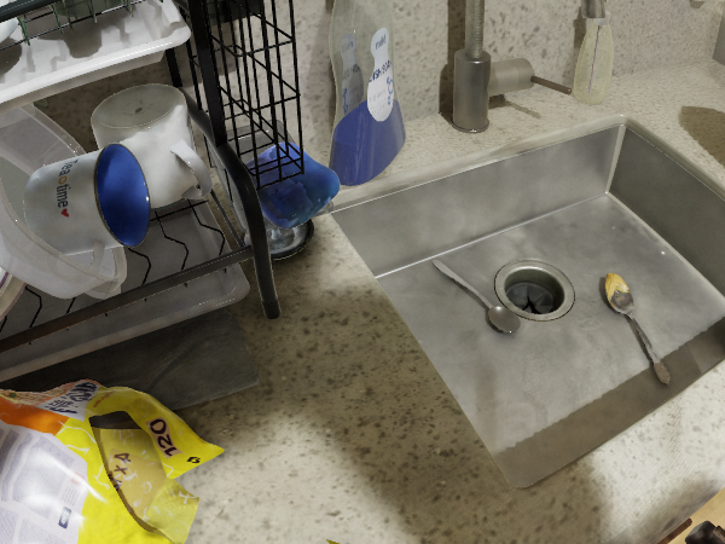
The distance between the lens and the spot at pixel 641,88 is 87.7 cm.
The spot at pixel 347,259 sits 57.9 cm from the camera.
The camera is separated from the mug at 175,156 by 51.0 cm.
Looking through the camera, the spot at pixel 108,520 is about 31.0 cm away.
